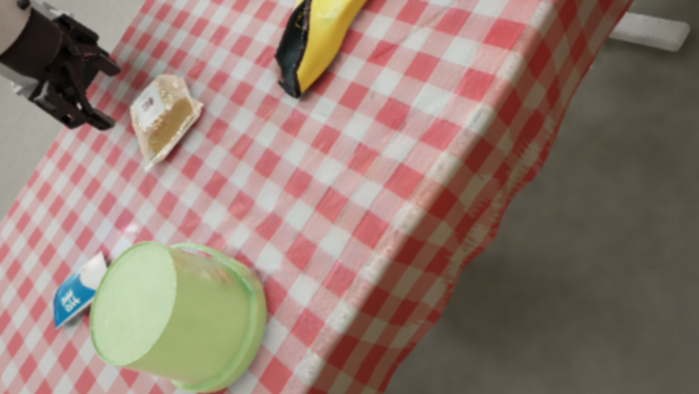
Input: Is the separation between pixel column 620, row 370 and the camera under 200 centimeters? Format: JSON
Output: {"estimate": true}
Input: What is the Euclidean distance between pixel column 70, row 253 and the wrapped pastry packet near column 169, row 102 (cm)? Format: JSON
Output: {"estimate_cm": 27.9}
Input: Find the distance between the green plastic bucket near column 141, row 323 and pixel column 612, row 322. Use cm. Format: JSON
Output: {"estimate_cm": 90.1}
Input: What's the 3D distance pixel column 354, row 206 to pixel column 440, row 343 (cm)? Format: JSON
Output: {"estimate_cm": 74.8}
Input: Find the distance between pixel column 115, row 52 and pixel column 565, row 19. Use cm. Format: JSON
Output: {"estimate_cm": 75.1}
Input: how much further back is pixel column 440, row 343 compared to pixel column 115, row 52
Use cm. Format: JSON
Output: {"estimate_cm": 26.5}
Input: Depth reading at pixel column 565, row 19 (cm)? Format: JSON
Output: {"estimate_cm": 60.5}
